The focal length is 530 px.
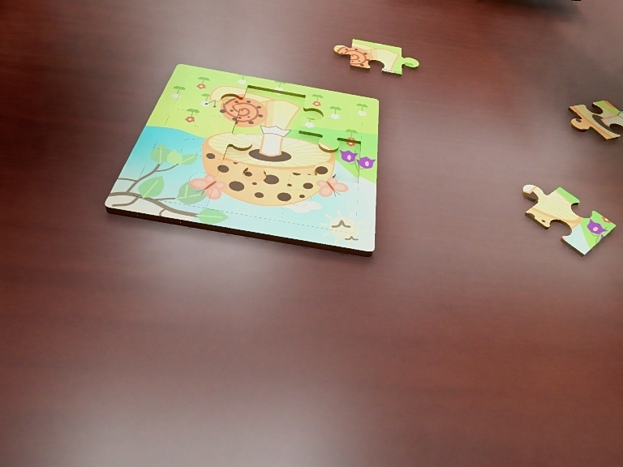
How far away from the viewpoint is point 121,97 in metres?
0.349

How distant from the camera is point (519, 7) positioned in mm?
534

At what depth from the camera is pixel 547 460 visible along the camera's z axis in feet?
0.738

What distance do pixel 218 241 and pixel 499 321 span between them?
15.0 centimetres

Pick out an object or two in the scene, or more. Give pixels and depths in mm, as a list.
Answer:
- mushroom puzzle board (272, 126): 345 mm

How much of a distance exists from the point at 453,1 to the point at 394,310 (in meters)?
0.383

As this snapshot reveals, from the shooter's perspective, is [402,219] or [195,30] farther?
[195,30]

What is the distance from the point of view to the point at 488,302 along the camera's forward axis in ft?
0.910

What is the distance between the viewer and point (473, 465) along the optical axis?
219 millimetres

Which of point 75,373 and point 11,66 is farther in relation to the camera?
point 11,66

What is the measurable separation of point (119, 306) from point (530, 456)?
0.192m

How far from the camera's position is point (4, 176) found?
0.948 ft

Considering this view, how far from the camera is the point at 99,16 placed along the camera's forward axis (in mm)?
412

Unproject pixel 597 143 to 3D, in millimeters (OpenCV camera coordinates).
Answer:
(211, -67, 391)

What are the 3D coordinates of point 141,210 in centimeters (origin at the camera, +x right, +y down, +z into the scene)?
(-8.9, -1.2, 27.9)

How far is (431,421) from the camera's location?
0.229m

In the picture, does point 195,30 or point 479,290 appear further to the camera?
point 195,30

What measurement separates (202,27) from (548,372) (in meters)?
0.348
